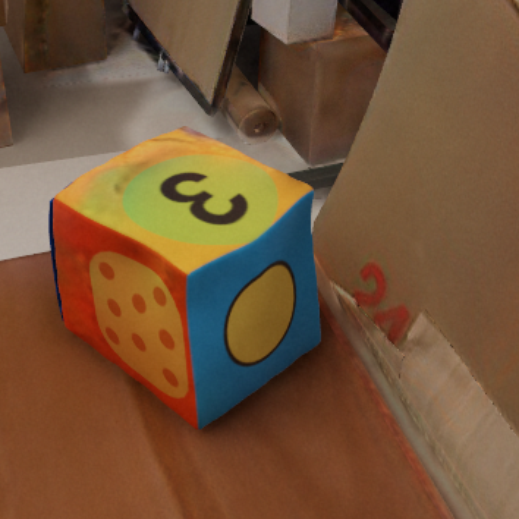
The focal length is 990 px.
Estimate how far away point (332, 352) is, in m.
0.438
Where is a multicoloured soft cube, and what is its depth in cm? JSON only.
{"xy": [175, 233], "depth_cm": 37.0}
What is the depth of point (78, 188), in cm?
39.6
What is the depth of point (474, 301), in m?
0.398
